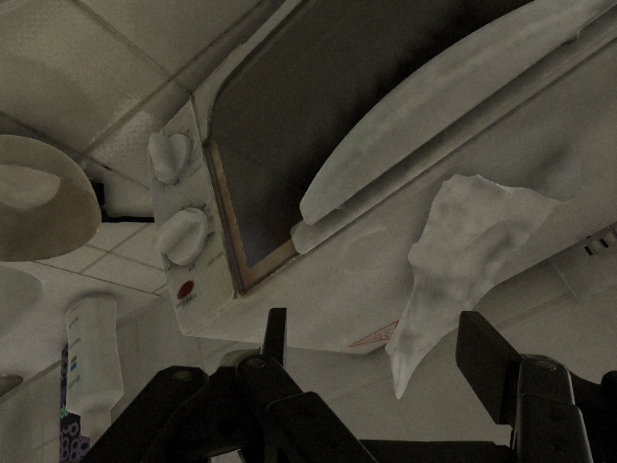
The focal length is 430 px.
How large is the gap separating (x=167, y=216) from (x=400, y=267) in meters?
0.171

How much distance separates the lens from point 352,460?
74 mm

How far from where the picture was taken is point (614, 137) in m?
0.224

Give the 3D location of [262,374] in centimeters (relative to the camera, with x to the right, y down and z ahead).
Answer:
(-1.2, 3.6, 10.7)

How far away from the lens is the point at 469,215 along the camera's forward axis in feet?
0.698

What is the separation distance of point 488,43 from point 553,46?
2.6 cm

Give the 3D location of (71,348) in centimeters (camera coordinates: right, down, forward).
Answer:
(-30.0, 14.8, 54.0)

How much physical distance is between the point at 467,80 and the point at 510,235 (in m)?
0.113

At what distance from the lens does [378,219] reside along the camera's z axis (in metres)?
0.222

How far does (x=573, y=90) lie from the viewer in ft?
0.595

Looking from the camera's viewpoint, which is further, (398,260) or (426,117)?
(398,260)

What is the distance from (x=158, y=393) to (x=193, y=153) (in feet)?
0.795

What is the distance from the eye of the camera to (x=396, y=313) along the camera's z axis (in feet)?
1.161

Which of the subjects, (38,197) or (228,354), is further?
(38,197)

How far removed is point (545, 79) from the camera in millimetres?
170

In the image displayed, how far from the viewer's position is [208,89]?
32.1cm

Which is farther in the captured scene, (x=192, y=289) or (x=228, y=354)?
(x=192, y=289)

